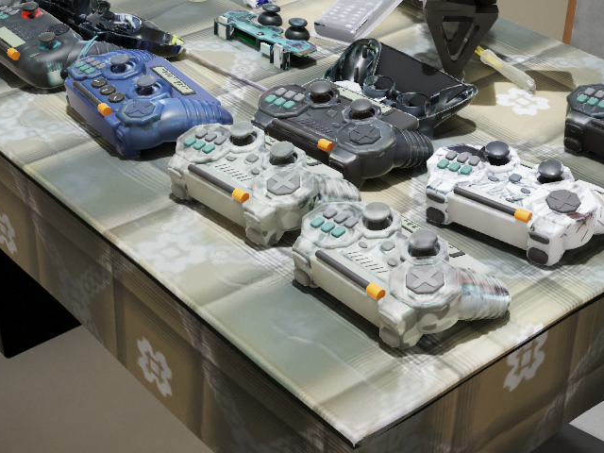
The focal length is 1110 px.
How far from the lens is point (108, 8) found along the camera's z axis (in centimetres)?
115.9

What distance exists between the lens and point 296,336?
0.774 meters

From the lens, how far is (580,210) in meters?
0.836

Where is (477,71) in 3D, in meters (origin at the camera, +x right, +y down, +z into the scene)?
(0.177, -0.157, 1.125)

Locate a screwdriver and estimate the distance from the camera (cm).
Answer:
[490,58], 112.3 cm

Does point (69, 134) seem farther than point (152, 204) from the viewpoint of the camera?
Yes

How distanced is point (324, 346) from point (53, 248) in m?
0.322

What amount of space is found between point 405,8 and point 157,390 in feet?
1.863

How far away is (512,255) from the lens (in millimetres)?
857

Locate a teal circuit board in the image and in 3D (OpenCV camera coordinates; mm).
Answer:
(239, 24), at (-66, -212, 1168)

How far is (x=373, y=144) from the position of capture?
917 mm

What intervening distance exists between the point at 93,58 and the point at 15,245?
19.0cm

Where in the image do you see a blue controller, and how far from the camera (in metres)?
(137, 88), 0.990 metres

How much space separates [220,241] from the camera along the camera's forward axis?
0.869 m

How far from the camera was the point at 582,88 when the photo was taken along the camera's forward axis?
1001mm

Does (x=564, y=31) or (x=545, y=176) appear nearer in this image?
(x=545, y=176)

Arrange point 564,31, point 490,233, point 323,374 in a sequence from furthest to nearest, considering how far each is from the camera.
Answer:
1. point 564,31
2. point 490,233
3. point 323,374

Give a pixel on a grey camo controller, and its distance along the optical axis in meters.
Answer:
(282, 179), 0.860 meters

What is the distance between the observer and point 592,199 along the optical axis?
842mm

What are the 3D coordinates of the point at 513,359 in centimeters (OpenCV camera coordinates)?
(15.0, 9.4, 78.6)

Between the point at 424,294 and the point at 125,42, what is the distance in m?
0.482
